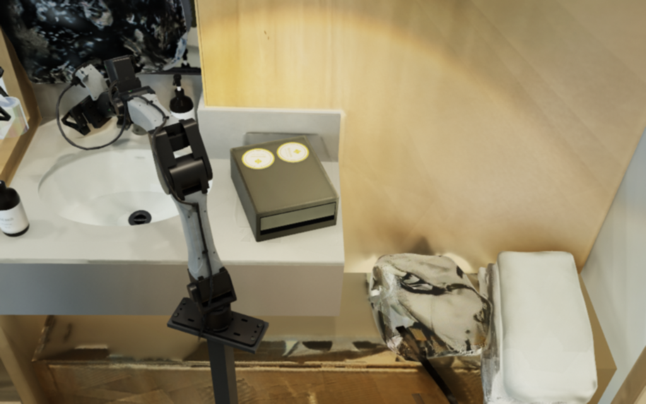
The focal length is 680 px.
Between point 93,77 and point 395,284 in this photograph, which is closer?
point 93,77

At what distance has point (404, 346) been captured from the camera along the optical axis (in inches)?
72.82

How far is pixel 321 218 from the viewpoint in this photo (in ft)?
5.202

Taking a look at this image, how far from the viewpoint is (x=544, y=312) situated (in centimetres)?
185.4

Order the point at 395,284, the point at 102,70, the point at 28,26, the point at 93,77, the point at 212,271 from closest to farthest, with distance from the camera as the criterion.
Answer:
the point at 212,271, the point at 93,77, the point at 28,26, the point at 102,70, the point at 395,284

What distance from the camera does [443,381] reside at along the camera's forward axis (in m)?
1.895

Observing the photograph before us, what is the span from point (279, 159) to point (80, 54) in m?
0.583

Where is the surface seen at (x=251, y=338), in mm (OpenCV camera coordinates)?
(-154, 294, 1454)

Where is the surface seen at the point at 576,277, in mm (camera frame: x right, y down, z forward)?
(719, 214, 1916)

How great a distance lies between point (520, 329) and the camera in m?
1.830

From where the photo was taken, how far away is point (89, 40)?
1.687m

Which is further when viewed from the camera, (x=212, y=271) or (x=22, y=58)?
(x=22, y=58)

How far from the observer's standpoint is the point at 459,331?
6.096 ft

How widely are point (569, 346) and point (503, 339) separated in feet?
0.556

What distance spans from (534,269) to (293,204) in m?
0.807

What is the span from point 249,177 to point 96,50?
0.529 m

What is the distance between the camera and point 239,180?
1626mm
